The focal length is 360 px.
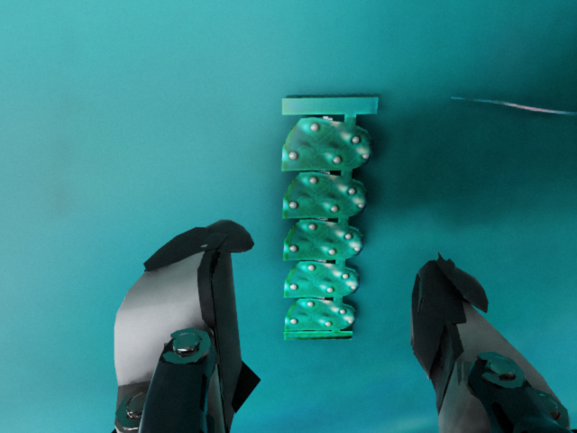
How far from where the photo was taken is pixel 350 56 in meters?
0.12

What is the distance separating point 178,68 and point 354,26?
0.205 feet

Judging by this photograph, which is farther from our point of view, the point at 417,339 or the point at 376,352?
the point at 376,352

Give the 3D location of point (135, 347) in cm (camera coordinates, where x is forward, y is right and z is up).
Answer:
(7.3, -3.1, -2.7)

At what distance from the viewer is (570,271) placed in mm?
167

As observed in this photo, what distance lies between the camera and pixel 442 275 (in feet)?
0.36

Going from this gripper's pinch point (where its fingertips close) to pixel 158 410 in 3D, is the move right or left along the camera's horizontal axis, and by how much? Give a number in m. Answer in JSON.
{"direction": "left", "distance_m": 0.032}

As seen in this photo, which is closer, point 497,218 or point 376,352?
point 497,218

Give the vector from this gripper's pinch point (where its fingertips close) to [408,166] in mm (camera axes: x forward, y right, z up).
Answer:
(18, 35, 41)

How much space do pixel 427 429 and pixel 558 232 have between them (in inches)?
5.62

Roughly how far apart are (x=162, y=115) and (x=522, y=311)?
18.8 cm

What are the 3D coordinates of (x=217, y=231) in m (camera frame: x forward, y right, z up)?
(0.094, -0.019, -0.004)

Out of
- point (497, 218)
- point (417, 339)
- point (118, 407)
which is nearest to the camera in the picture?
point (118, 407)

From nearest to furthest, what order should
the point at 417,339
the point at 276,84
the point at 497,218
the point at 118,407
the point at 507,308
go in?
the point at 118,407, the point at 417,339, the point at 276,84, the point at 497,218, the point at 507,308

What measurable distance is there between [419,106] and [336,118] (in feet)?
0.10

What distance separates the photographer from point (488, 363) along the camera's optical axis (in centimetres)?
7.1

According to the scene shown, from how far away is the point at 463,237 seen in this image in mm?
158

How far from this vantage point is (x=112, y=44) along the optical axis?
12.3 cm

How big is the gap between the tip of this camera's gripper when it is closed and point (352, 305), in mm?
59

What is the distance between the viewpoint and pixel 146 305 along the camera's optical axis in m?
0.07

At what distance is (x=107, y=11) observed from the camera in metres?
0.12

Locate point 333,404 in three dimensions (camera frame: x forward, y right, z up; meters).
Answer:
(0.210, 0.026, -0.110)

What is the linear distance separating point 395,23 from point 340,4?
1.9cm

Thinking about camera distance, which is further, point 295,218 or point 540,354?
point 540,354

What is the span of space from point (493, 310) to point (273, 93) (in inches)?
5.81

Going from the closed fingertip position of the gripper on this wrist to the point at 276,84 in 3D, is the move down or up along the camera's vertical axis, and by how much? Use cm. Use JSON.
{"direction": "up", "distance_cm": 6.8}

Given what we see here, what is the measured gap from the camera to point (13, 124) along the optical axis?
0.446 feet
